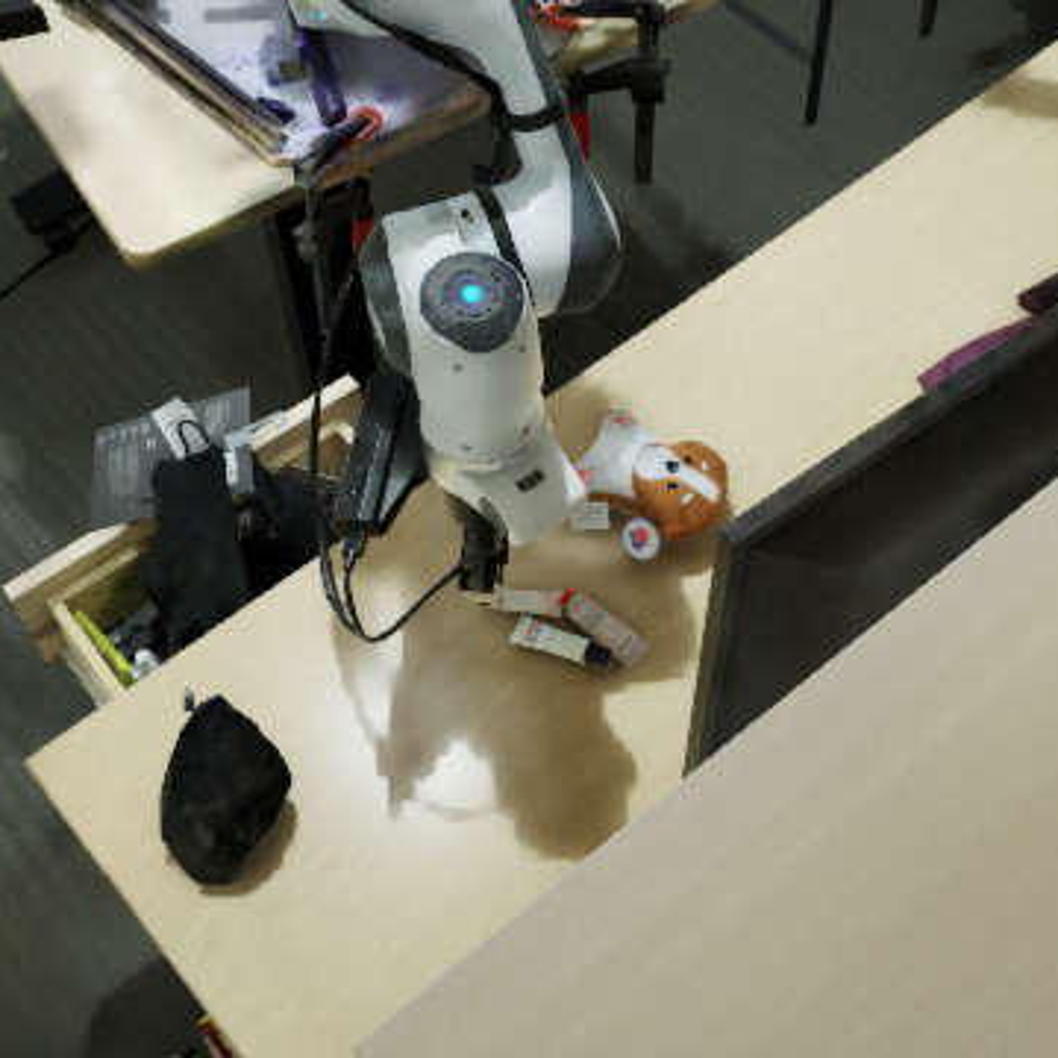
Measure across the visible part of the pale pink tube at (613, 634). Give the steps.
True size ≈ 7.3 cm
Edge pixels: (573, 597), (640, 658)
Size in the image = sqrt((640 - 573)^2 + (658 - 597)^2) = 91 px
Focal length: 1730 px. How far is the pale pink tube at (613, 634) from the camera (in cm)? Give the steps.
Depth = focal length * true size / size in the image = 1730 * 7.3 / 91 = 138.8 cm
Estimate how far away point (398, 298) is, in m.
1.155
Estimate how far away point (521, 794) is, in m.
1.336
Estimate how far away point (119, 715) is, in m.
1.383
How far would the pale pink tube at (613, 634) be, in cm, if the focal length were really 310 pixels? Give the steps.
Depth = focal length * true size / size in the image = 310 * 7.3 / 91 = 24.9 cm
